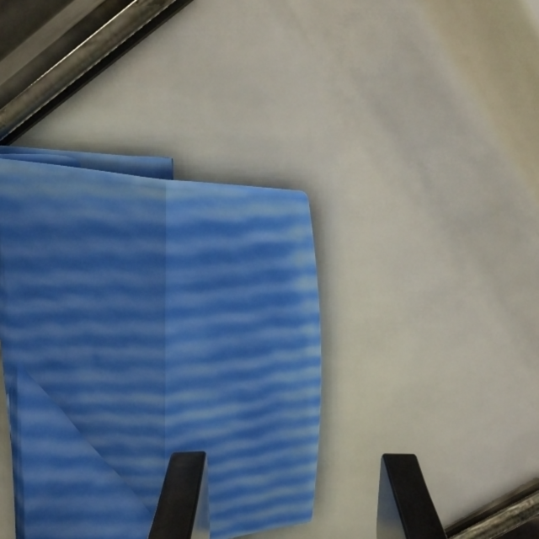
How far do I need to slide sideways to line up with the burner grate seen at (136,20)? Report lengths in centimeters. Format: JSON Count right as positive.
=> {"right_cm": -3.6}
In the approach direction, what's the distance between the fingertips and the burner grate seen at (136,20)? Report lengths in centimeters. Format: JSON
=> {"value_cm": 4.9}
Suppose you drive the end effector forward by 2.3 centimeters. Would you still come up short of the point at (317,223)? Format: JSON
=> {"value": true}
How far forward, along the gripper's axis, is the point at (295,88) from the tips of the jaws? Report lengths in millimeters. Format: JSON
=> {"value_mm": 56}
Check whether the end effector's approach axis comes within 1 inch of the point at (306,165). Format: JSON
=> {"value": false}
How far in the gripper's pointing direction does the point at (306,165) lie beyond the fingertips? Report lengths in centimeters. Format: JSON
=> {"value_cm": 5.6}
